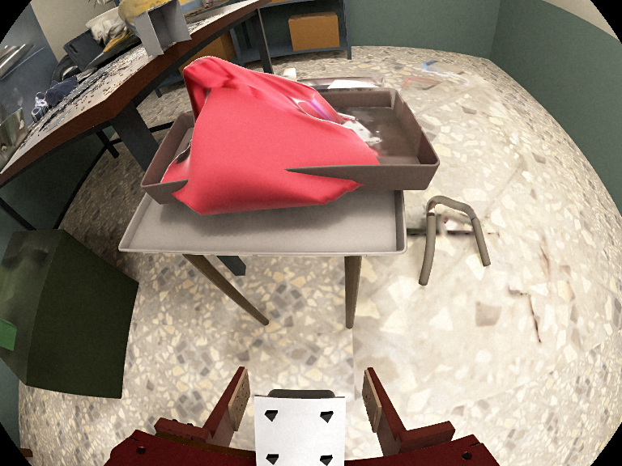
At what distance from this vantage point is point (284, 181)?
23.6cm

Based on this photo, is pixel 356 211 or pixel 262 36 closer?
pixel 356 211

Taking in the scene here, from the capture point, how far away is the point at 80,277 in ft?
1.997

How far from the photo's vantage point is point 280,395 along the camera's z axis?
7.0 centimetres

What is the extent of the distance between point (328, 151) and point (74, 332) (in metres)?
0.968

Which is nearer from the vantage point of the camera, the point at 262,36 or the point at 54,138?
the point at 54,138

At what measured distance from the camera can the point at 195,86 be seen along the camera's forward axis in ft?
0.823

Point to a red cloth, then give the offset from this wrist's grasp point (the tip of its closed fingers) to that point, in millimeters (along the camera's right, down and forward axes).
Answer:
(278, 120), offset (-31, -217, 99)

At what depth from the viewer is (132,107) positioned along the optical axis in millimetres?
335

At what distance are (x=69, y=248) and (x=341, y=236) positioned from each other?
0.906 metres

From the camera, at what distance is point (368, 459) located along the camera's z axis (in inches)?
2.45

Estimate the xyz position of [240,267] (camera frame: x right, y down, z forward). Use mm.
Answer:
(-251, 123, 870)

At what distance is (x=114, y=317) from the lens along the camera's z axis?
2.452ft

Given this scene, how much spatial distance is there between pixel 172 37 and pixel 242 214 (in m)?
0.410

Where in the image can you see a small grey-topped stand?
[223,285]

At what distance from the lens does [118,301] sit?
787 mm

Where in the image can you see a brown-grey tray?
(402,152)

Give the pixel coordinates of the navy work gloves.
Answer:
(72,83)

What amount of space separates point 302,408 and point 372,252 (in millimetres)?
188

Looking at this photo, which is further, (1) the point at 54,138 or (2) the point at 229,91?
(1) the point at 54,138

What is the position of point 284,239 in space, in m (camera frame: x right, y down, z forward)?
(-0.028, 0.007, 0.270)
